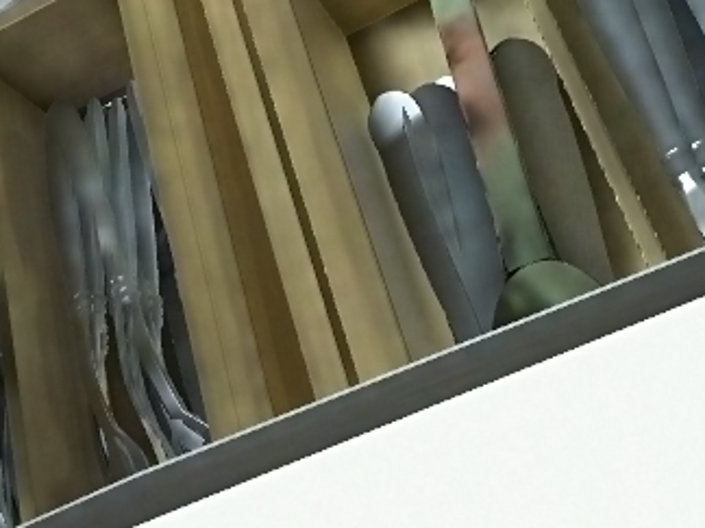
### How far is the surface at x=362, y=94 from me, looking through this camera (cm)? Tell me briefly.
Roughly 37.2 cm from the viewpoint.

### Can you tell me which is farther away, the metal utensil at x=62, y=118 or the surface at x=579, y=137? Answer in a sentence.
My answer is the metal utensil at x=62, y=118.

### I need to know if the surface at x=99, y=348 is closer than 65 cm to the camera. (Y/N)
Y.

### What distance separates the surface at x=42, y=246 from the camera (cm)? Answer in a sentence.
I'd estimate 37.6 cm.

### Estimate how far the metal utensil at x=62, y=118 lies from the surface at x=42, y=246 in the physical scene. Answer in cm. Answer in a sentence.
My estimate is 5.2 cm.

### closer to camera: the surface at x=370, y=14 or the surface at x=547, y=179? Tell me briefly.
The surface at x=547, y=179, by the look of it.

